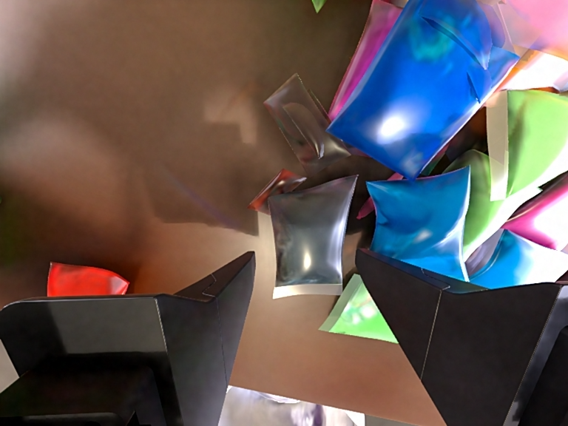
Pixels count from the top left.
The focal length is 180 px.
Operator: Can you see whether point <304, 424> or the grey bag @ <304, 253> is farther from the camera?
Robot: point <304, 424>
Operator: If you measured straight from the grey bag @ <304, 253> to point <32, 171> with a ruler, what would you get?
Robot: ~17.2 cm
Operator: Where along the depth axis is point <368, 197>, counting from the camera?
Robot: ~12.0 cm
Operator: How far is point <59, 115> from point <368, 197>?
Robot: ~19.0 cm
Operator: How far does point <396, 137> lie from the point of view of this shot?
Robot: ~8.6 cm
Operator: how far away is point <32, 171> from the camera in this shot
Robot: ~11.1 cm
